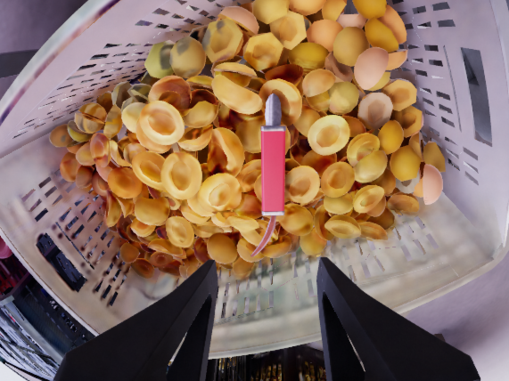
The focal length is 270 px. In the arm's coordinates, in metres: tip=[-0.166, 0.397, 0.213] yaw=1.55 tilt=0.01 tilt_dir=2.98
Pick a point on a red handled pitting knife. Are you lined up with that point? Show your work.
Red handled pitting knife: at (273, 192)
Spot straight below the gripper: (270, 146)
Gap right in the picture: about 0.003 m
Gap up in the picture: about -0.048 m
Picture right, in the arm's axes = (cos(yaw), sin(yaw)) = (cos(1.55), sin(1.55)) = (0.021, 1.000)
Picture up, in the arm's axes = (-sin(yaw), cos(yaw)) = (-1.000, 0.021)
Move = gap right * picture right + gap up * picture up = 0.003 * (0.021, 1.000) + (-0.048) * (-1.000, 0.021) = (0.048, 0.002) m
New position = tip + move = (-0.166, 0.397) + (0.048, 0.002) = (-0.118, 0.399) m
Length of the move = sqrt(0.048^2 + 0.002^2) = 0.048 m
Lined up (within 0.02 m)? 0.048 >= 0.02, so no
